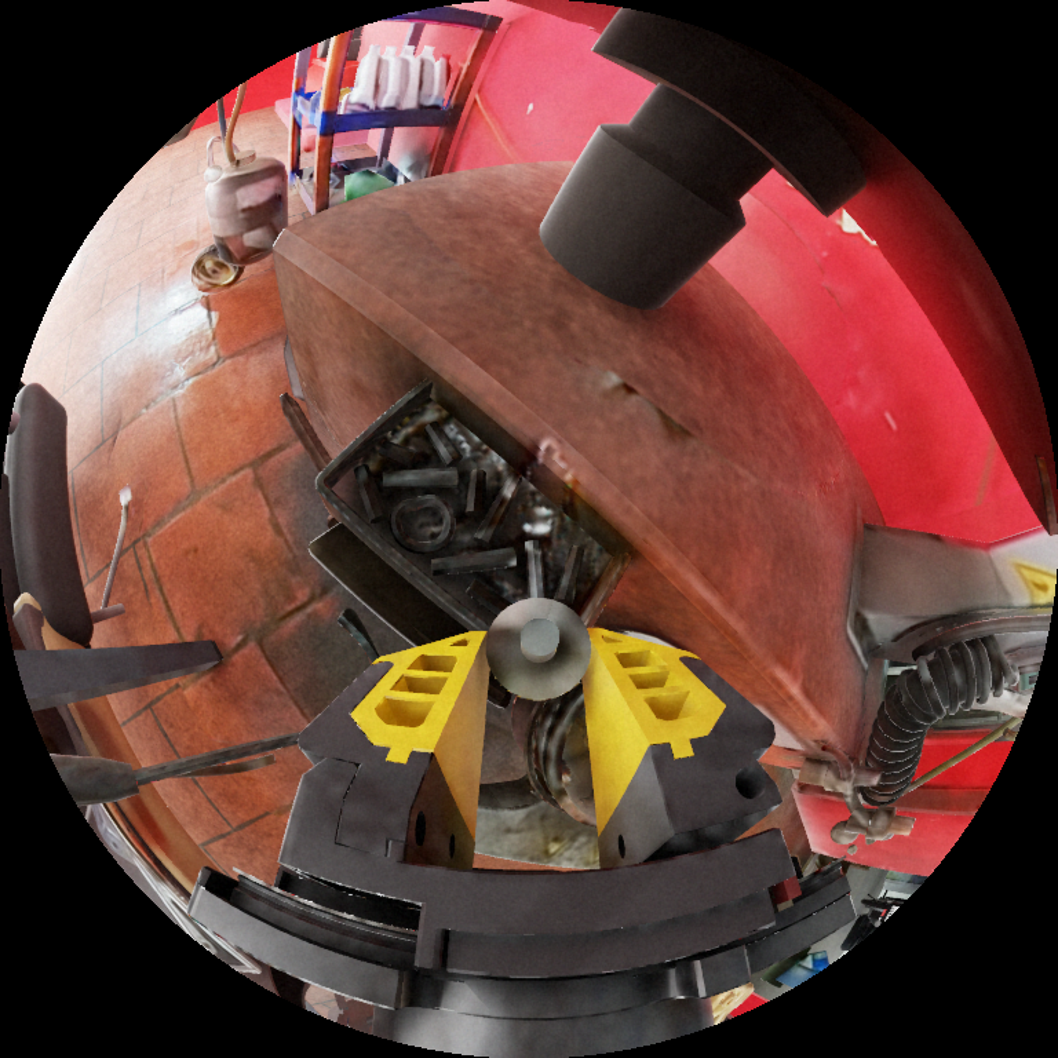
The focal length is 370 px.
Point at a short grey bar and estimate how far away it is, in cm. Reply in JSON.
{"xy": [426, 478], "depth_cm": 16.5}
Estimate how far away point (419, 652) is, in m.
0.090
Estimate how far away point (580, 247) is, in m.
0.188
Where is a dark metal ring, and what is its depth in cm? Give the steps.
Location: (444, 539)
Edge pixels: (391, 534), (454, 517)
Size in the image = sqrt((454 - 391)^2 + (534 - 517)^2) = 65 px
True size ≈ 3.1 cm
Distance = focal length * true size / size in the image = 370 * 3.1 / 65 = 17.6 cm
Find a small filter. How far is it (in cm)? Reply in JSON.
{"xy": [544, 641], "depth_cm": 8.8}
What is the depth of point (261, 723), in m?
0.475
